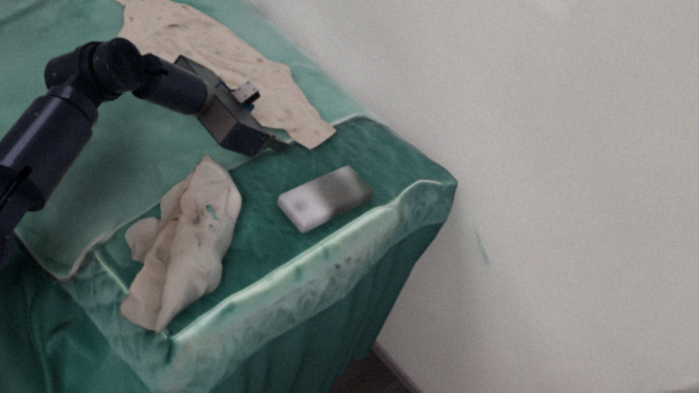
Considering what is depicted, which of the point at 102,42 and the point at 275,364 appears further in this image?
the point at 275,364

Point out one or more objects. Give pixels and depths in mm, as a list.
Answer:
- crumpled baby garment [205, 209]: 854 mm

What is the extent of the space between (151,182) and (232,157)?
0.465 ft

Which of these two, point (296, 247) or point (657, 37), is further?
point (296, 247)

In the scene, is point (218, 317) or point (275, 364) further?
point (275, 364)

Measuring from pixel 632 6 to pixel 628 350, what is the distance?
1.781ft

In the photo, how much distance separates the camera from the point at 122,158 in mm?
977

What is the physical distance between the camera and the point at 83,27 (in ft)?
3.795

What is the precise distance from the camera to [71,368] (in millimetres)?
877

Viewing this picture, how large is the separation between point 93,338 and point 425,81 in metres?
0.687

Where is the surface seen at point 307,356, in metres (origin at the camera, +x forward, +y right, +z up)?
(1.082, -0.074, -0.280)

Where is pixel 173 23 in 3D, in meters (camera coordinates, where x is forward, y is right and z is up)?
(1.209, -0.342, 0.336)

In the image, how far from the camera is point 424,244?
120.1cm

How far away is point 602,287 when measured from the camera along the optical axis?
1022mm

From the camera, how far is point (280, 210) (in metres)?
0.984

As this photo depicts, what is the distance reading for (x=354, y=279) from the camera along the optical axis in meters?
1.004

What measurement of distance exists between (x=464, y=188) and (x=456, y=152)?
0.234 feet

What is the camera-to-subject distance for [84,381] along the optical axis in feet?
2.870
